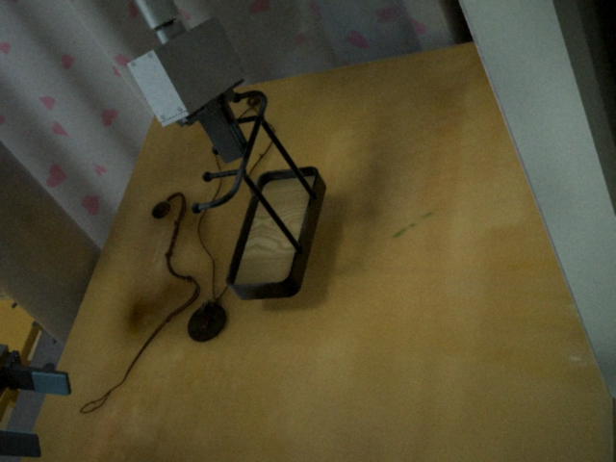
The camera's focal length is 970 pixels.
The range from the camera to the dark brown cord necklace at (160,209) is 1.53 meters.
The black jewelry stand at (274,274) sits 1.27 meters from the camera.
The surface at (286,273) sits 1.26 meters from the camera.
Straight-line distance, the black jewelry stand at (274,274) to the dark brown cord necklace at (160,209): 0.34 meters.
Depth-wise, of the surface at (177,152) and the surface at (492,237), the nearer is the surface at (492,237).
